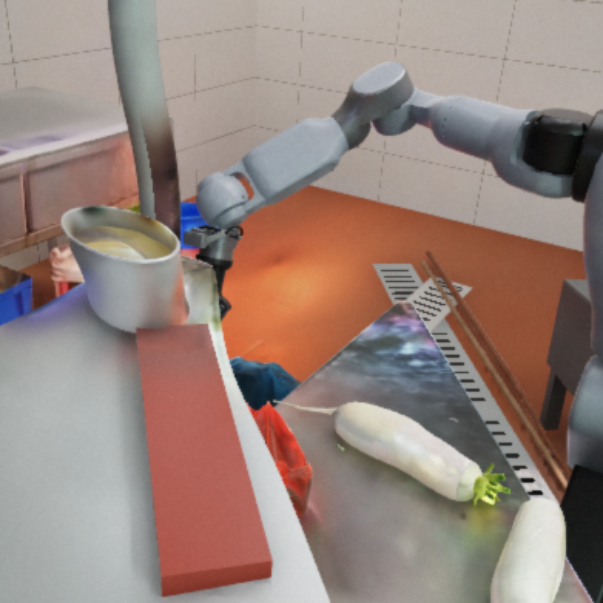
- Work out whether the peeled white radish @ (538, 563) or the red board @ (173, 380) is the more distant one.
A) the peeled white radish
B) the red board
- A
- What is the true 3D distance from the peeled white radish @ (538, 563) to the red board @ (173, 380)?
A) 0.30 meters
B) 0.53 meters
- B
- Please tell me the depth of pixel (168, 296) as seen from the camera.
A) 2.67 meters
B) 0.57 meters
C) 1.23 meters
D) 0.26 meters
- B
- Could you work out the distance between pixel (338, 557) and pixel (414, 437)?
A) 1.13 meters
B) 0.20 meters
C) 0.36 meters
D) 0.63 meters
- B
